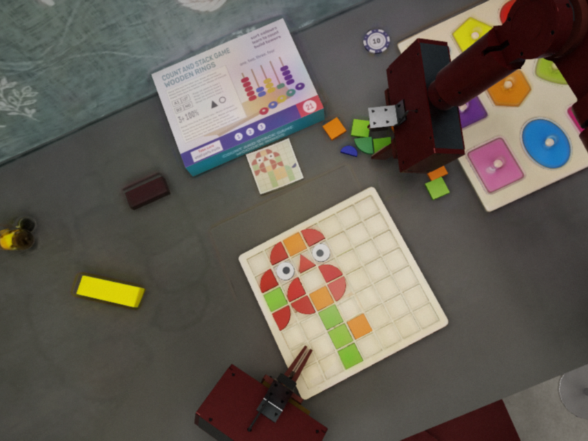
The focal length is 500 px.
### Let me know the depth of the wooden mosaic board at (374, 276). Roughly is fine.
Somewhere near 0.70 m.

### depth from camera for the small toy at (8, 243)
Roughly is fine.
I'd say 0.74 m.

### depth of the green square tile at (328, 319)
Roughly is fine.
Maybe 0.69 m.

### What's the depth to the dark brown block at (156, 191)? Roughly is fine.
0.74 m from the camera.

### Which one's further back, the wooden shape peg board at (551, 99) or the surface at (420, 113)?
The wooden shape peg board at (551, 99) is more distant.

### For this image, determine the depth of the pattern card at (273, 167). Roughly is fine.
That's 0.75 m.

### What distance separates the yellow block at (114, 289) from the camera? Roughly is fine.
The depth is 0.72 m.

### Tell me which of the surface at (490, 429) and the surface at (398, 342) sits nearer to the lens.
I'd say the surface at (398, 342).

